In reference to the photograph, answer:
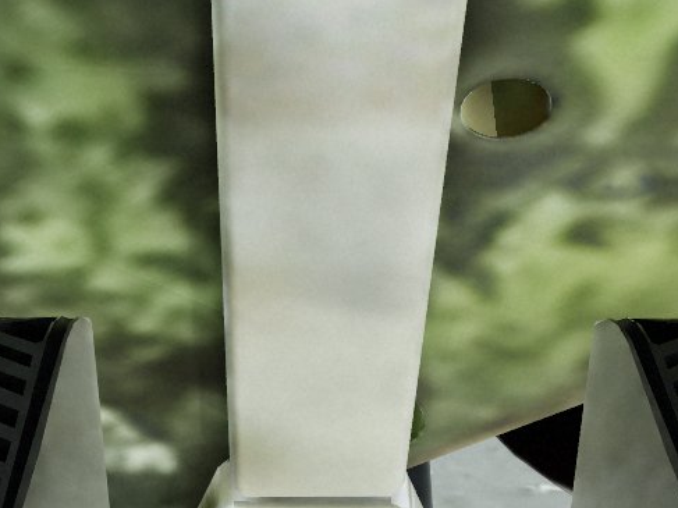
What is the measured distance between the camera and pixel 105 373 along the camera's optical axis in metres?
0.160

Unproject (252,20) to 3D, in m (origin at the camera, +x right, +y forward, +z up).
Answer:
(-0.006, 0.106, 0.016)

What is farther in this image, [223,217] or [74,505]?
[223,217]

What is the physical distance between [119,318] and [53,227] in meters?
0.016

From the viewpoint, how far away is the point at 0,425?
9.0 cm

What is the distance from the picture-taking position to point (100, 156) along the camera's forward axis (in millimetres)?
131

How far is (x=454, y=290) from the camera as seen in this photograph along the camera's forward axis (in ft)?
0.487

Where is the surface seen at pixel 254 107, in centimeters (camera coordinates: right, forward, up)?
(-0.6, 11.4, 1.1)

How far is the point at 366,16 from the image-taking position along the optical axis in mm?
106

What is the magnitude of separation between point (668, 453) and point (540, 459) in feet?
0.328

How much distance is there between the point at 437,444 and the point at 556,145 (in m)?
0.053

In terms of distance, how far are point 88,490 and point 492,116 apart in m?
0.049

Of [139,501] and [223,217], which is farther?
[139,501]

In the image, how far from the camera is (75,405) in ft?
0.331

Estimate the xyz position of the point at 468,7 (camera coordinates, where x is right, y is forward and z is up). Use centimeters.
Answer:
(1.0, 11.7, 1.9)

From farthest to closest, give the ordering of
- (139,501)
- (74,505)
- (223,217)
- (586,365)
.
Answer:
(139,501) > (586,365) > (223,217) > (74,505)

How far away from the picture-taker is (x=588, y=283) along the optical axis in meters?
0.148

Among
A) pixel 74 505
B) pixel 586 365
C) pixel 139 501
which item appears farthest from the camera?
pixel 139 501

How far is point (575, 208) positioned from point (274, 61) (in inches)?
1.57

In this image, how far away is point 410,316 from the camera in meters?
0.137

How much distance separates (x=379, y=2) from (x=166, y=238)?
0.142 feet

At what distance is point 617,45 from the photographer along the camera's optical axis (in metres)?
0.121
